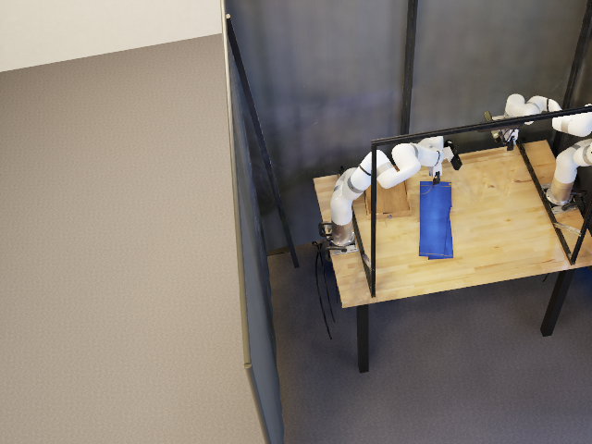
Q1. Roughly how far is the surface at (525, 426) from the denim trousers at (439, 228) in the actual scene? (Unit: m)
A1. They're about 1.14 metres apart.

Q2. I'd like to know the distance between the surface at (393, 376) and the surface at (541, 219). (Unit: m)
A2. approx 1.15 metres

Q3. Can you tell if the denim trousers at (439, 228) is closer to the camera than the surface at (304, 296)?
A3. Yep.

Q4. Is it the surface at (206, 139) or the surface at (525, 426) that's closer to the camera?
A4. The surface at (525, 426) is the nearer one.

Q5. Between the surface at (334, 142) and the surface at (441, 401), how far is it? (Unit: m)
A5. approx 1.47 metres

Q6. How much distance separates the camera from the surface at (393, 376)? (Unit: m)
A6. I'd estimate 4.44 metres.

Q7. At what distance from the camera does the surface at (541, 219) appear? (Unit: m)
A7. It's roughly 4.01 metres from the lens.

